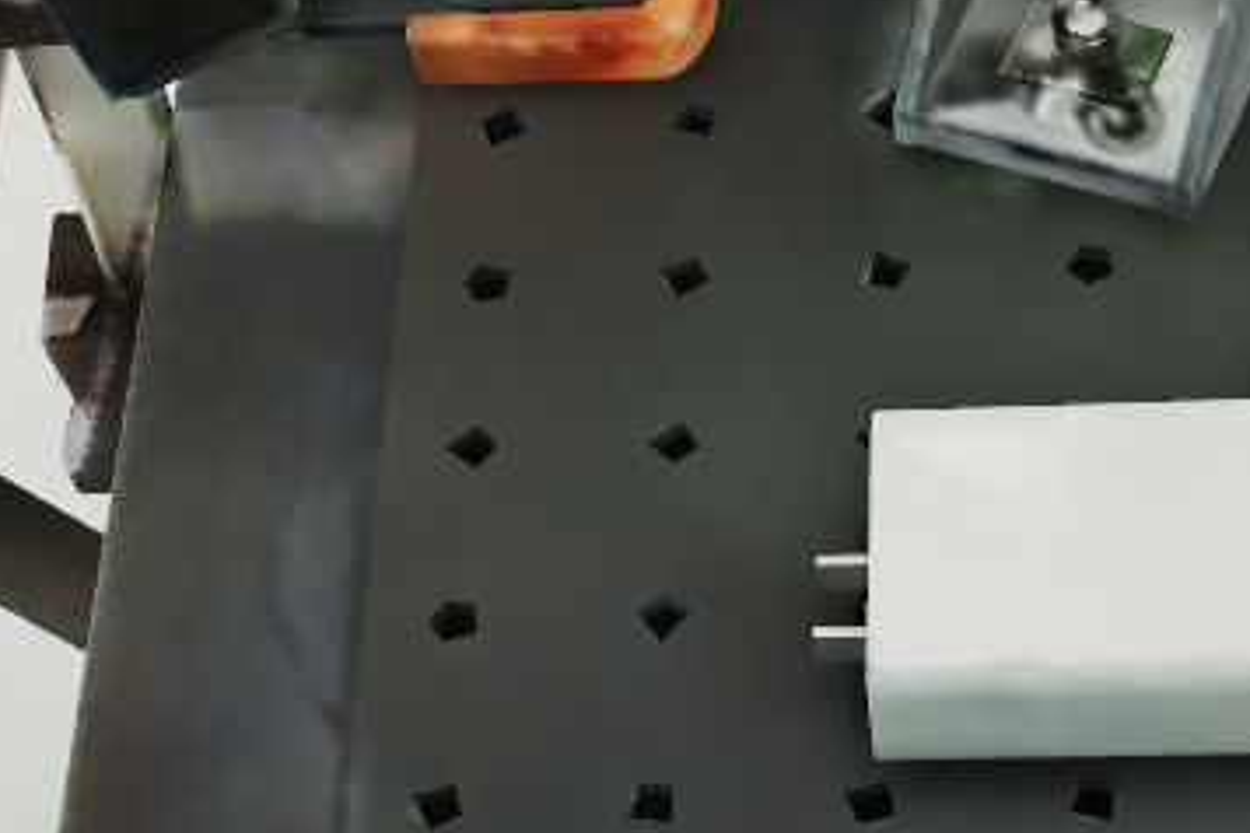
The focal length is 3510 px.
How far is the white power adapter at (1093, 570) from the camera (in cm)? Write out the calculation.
True span ≈ 4.0 cm
Opposite edges: (1091, 406), (1097, 755)
Span in pixels = √((1097 - 1091)² + (755 - 406)²) = 349 px
Distance = focal length · true span / span in pixels = 3510 · 4.0 / 349 = 40.2 cm
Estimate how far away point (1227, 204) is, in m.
0.44
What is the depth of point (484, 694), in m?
0.42
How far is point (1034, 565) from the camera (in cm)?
39.2
